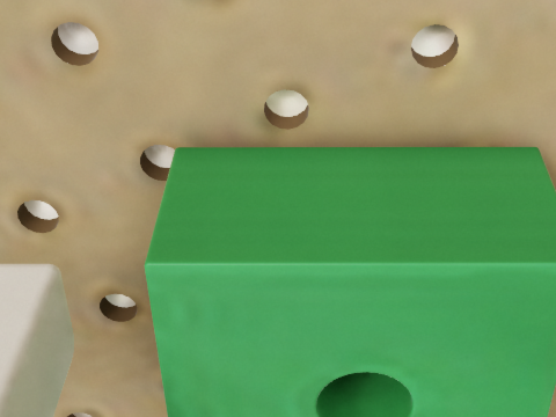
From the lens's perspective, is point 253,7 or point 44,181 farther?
point 44,181

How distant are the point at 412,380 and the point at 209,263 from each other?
0.04 metres

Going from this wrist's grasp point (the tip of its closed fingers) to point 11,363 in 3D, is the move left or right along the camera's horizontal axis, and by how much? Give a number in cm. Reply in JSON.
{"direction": "left", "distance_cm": 4.1}

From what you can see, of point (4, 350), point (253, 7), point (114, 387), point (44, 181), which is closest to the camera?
point (4, 350)

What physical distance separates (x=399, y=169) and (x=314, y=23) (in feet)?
0.09

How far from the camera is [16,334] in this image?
0.361 feet

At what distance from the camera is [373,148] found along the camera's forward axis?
0.14 m

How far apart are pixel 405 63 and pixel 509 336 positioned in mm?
45

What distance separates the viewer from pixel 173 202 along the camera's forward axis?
12.8cm

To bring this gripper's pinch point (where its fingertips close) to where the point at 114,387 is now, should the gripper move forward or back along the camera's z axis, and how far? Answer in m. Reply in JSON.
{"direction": "forward", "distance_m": 0.054}

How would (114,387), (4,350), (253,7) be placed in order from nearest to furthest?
1. (4,350)
2. (253,7)
3. (114,387)

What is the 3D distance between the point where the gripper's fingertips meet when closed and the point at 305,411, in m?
0.02

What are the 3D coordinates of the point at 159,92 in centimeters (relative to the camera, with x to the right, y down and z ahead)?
(-1.9, -1.9, 13.7)

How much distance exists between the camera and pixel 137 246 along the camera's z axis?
156 millimetres

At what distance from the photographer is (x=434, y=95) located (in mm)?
135

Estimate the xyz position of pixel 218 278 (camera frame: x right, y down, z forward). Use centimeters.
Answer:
(-0.8, 1.0, 11.7)

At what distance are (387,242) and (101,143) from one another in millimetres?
54

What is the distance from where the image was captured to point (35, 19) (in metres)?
0.13

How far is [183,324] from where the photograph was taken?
0.403 feet

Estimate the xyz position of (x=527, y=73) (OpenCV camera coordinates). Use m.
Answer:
(0.040, -0.022, 0.132)

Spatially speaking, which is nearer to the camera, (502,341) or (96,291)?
(502,341)

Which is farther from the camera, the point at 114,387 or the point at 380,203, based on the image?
the point at 114,387

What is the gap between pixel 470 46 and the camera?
13.0 centimetres

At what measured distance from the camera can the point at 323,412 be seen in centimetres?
13.6

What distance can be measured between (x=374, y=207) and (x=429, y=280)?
15 millimetres

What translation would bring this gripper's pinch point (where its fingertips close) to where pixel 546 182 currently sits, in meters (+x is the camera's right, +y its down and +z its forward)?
(0.035, -0.020, 0.004)
